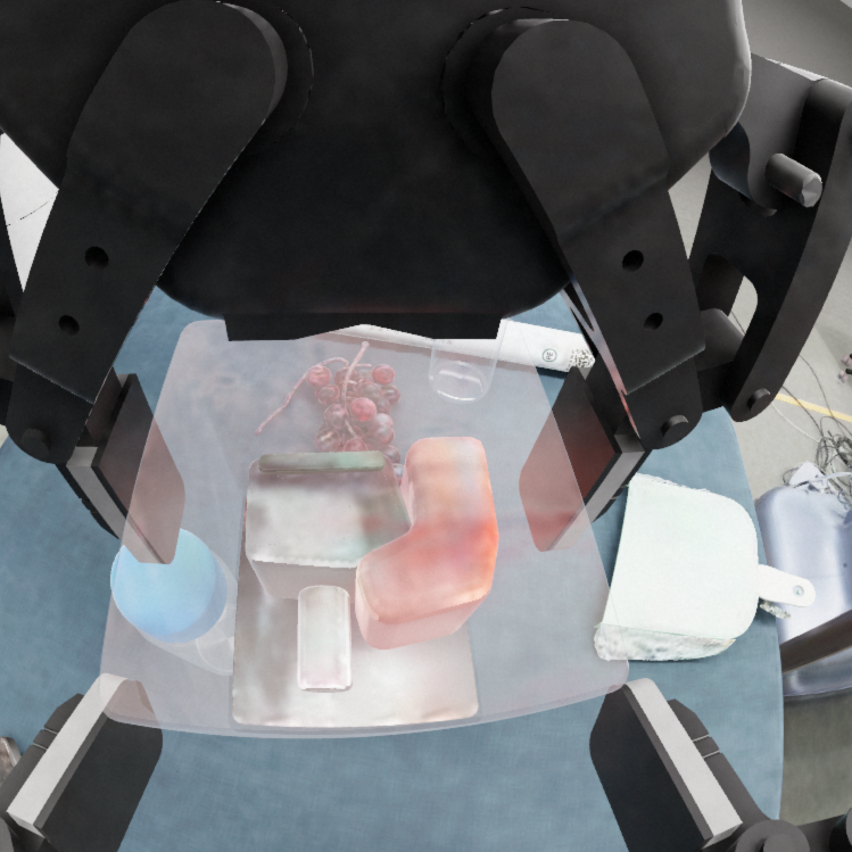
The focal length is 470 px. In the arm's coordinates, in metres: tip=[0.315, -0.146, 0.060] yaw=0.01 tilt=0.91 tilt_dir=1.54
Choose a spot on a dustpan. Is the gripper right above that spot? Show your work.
Dustpan: pixel (696, 556)
Going straight down, the gripper lands at: (366, 721)
Offset right in the image ≈ 0.245 m
Offset up in the image ≈ 0.093 m
Image right, in the arm's axes = (cos(yaw), sin(yaw)) = (cos(0.01), sin(0.01)) = (1.000, 0.010)
Image up, in the arm's axes = (-sin(yaw), cos(yaw)) = (-0.010, 1.000)
Move = offset right · image right + offset up · image up = 0.245 · (1.000, 0.010) + 0.093 · (-0.010, 1.000) = (0.244, 0.095) m
Goal = tip + move = (0.315, -0.146) + (0.244, 0.095) = (0.559, -0.051) m
Length of the move = √(0.244² + 0.095²) = 0.262 m
Lined up (within 0.02 m)? 0.262 ≥ 0.02, so no
